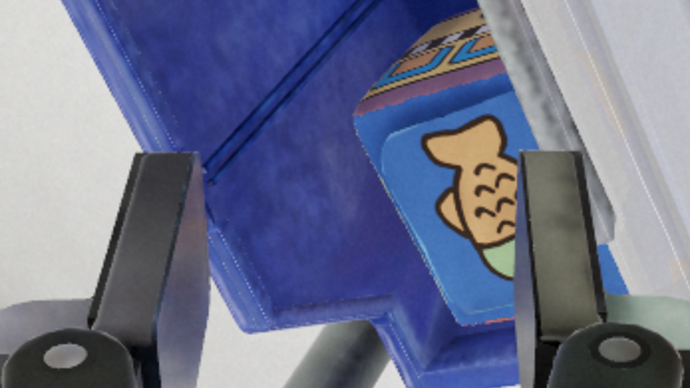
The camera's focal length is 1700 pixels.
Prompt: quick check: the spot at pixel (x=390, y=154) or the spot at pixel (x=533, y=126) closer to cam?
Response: The spot at pixel (x=533, y=126), by the look of it.

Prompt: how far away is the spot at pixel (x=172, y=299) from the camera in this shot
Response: Looks like 7 in.

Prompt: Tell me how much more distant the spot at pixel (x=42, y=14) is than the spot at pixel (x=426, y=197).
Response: I'd say 43 in.

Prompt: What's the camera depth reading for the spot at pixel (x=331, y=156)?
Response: I'd say 20 in.

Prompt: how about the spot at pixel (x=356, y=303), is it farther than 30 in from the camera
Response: nope

